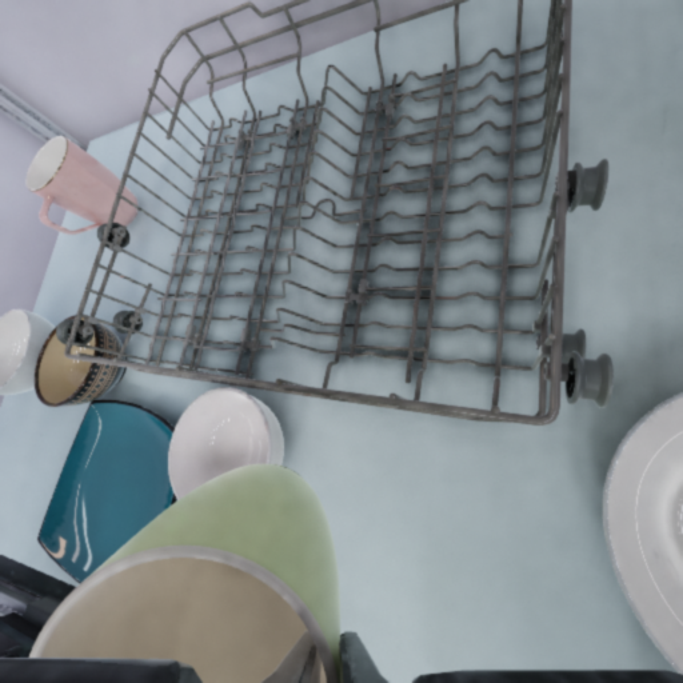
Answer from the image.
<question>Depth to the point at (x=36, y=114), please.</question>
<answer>about 59.9 cm</answer>
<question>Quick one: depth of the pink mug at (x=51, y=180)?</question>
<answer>about 42.4 cm</answer>
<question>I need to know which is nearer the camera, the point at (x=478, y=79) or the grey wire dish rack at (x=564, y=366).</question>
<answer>the grey wire dish rack at (x=564, y=366)</answer>
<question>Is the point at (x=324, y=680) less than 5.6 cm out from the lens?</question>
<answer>no</answer>
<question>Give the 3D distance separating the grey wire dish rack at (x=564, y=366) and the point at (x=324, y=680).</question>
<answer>about 17.6 cm</answer>
